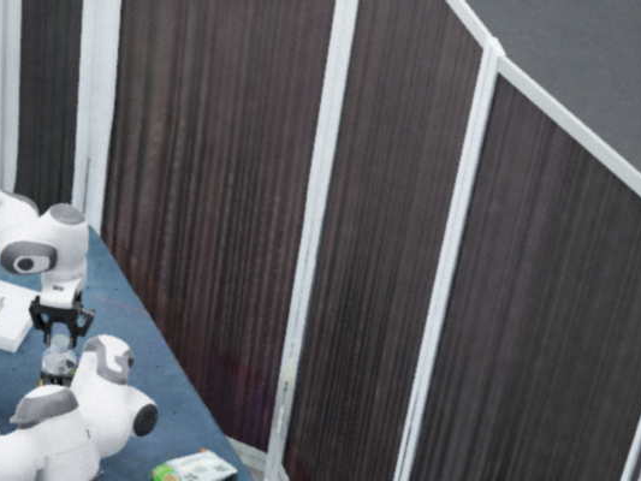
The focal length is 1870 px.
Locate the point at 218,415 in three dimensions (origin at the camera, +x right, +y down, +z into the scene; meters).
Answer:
(-0.264, 0.452, 4.826)

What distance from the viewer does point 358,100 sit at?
3.998 metres

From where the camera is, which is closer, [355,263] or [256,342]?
[355,263]

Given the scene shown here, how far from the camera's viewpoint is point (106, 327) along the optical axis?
13.675 ft

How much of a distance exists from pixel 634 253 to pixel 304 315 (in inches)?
56.38

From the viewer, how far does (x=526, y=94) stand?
3301 mm

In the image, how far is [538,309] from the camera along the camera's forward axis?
135.92 inches

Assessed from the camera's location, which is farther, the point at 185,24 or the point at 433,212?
the point at 185,24

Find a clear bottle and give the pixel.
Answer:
(53,361)

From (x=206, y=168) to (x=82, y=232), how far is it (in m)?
0.778

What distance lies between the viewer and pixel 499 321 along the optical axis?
3571 millimetres

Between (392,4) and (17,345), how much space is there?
1.115m

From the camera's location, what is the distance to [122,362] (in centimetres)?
354.6

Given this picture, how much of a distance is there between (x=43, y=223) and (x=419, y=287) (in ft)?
2.564

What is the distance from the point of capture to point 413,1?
3669mm

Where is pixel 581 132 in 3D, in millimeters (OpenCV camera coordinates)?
(448, -185, 3197)

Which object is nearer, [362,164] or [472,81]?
[472,81]

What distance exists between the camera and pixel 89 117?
4434mm
